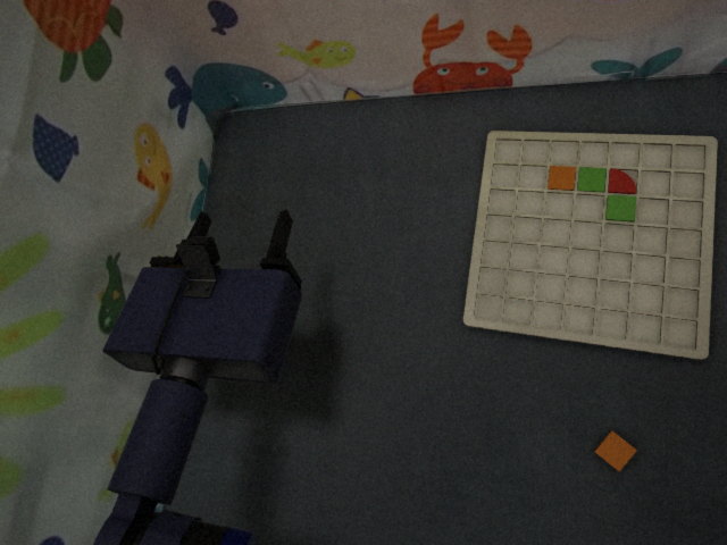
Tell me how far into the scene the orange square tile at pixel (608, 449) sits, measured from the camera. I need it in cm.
Approximately 48 cm.
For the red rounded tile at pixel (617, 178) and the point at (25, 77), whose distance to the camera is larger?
The red rounded tile at pixel (617, 178).
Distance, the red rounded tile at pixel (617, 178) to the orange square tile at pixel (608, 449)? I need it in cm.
Approximately 27 cm.
